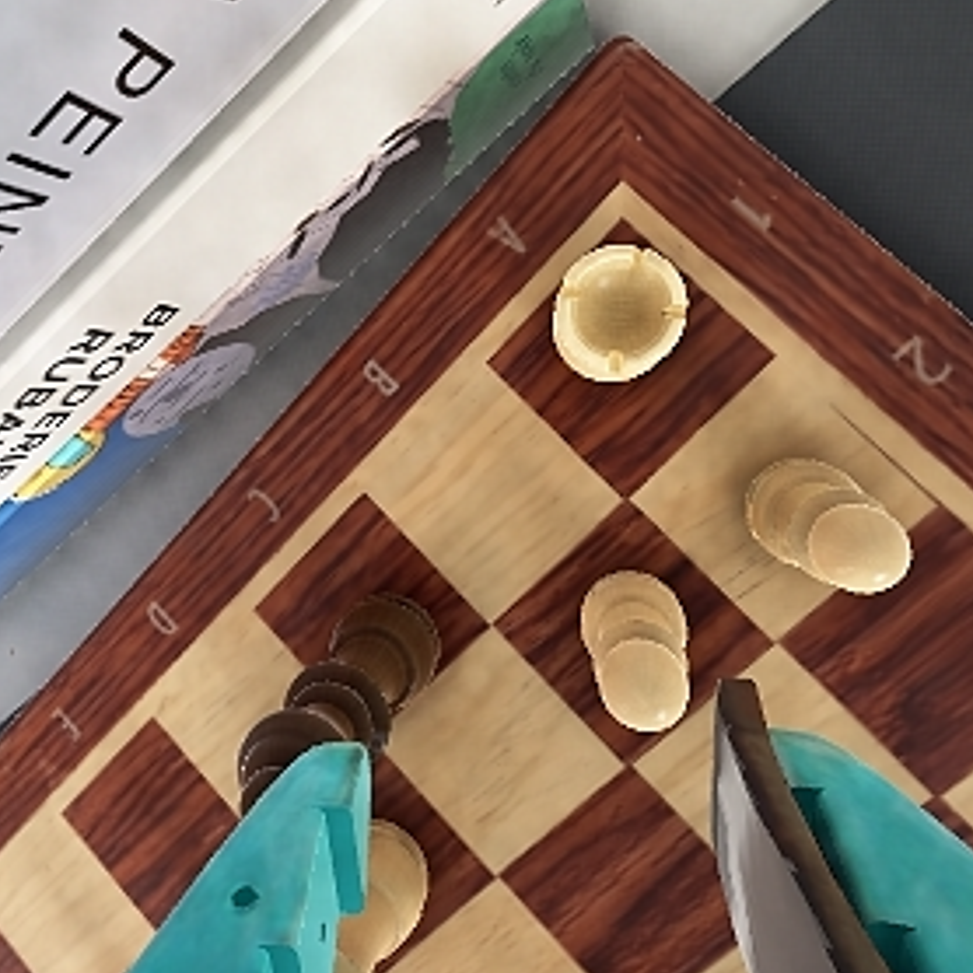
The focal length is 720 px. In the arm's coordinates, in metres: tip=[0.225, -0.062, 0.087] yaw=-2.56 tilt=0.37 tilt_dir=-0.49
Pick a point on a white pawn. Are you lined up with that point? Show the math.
White pawn: at (841, 537)
Going straight down, the gripper lands at: (583, 564)
Gap right in the picture ≈ 0.028 m
Gap up in the picture ≈ 0.012 m
Picture right, in the arm's axes = (cos(yaw), sin(yaw)) = (cos(-2.56), sin(-2.56)) = (-0.836, -0.549)
Picture up, in the arm's axes = (-sin(yaw), cos(yaw)) = (0.549, -0.836)
Move = gap right × picture right + gap up × picture up = 0.028 × (-0.836, -0.549) + 0.012 × (0.549, -0.836) = (-0.017, -0.025) m
Goal = tip + move = (0.225, -0.062) + (-0.017, -0.025) = (0.208, -0.087) m
Length of the move = √((-0.017)² + (-0.025)²) = 0.030 m
Lined up (within 0.02 m)? 0.030 ≥ 0.02, so no
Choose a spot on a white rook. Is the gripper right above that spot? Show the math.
White rook: at (600, 316)
Going straight down, the gripper lands at: (583, 564)
Gap right in the picture ≈ 0.002 m
Gap up in the picture ≈ 0.038 m
Picture right, in the arm's axes = (cos(yaw), sin(yaw)) = (cos(-2.56), sin(-2.56)) = (-0.836, -0.549)
Picture up, in the arm's axes = (-sin(yaw), cos(yaw)) = (0.549, -0.836)
Move = gap right × picture right + gap up × picture up = 0.002 × (-0.836, -0.549) + 0.038 × (0.549, -0.836) = (0.019, -0.033) m
Goal = tip + move = (0.225, -0.062) + (0.019, -0.033) = (0.244, -0.095) m
Length of the move = √(0.019² + (-0.033)²) = 0.038 m
Lined up (within 0.02 m)? 0.038 ≥ 0.02, so no
